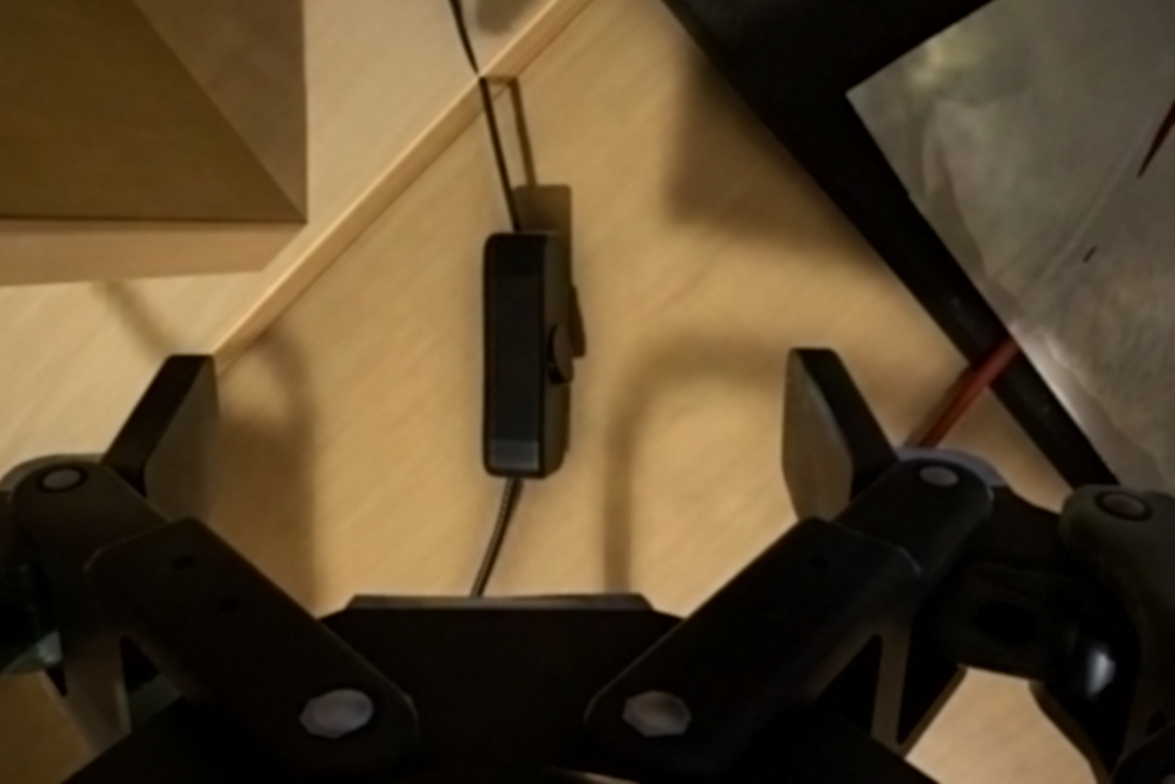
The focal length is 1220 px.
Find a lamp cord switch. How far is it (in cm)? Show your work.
Pixel: (532, 403)
Opposite edges: (527, 231), (527, 479)
Apparent size = 479 - 231 = 248 px
Actual size ~ 5.8 cm
Depth = focal length * actual size / apparent size = 1220 * 5.8 / 248 = 28.5 cm
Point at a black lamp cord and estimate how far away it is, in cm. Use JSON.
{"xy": [509, 503], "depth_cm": 29.8}
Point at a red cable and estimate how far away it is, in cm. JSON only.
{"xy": [994, 358], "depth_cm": 26.0}
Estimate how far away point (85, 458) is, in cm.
15.5
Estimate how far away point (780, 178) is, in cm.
28.2
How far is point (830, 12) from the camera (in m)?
0.269
